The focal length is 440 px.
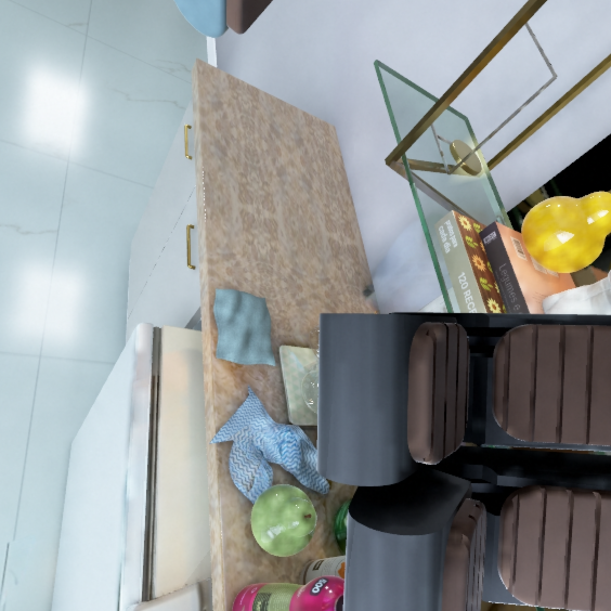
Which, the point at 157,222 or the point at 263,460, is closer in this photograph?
the point at 263,460

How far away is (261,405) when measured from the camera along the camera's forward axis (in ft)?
2.462

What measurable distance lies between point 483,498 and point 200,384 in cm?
77.5

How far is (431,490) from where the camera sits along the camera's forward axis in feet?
0.190

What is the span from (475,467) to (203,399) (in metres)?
0.768

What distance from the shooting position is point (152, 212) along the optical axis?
1.463 meters

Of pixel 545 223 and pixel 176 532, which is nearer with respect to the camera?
pixel 545 223

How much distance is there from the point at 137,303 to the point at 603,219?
4.238 feet

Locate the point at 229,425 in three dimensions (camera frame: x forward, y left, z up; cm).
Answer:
(69.8, 12.2, -19.4)

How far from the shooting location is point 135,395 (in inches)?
28.81

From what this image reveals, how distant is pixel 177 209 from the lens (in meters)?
1.192

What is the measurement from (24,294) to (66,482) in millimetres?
644

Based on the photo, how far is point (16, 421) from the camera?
51.09 inches

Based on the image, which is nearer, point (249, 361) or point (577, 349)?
point (577, 349)

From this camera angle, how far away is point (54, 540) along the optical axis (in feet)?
3.918

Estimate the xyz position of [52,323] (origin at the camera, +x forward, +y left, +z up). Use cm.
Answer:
(150.3, 84.7, -6.6)

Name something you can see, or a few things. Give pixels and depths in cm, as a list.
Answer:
- grey blue cloth (239,324): 79.1 cm
- blue zigzag cloth (251,427): 71.3 cm
- cookbook (455,225): 55.2 cm
- pink bottle (311,602): 43.4 cm
- yellow pear (557,236): 51.8 cm

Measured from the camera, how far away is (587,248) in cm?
51.3
